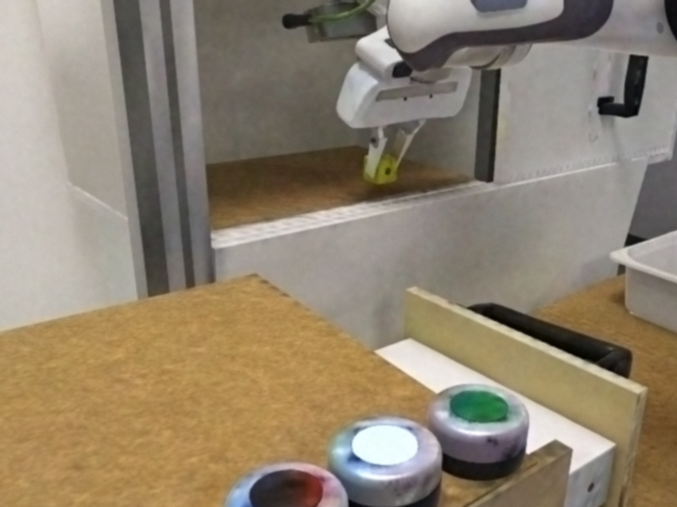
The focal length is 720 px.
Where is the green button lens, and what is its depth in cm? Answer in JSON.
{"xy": [487, 408], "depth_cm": 48.8}
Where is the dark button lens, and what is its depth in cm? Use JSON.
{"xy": [272, 501], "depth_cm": 39.0}
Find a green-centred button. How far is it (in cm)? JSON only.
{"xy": [507, 443], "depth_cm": 47.1}
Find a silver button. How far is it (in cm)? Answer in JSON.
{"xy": [390, 495], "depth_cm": 42.0}
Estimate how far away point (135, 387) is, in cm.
56.1
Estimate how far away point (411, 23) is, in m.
0.73
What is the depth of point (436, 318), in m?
0.88
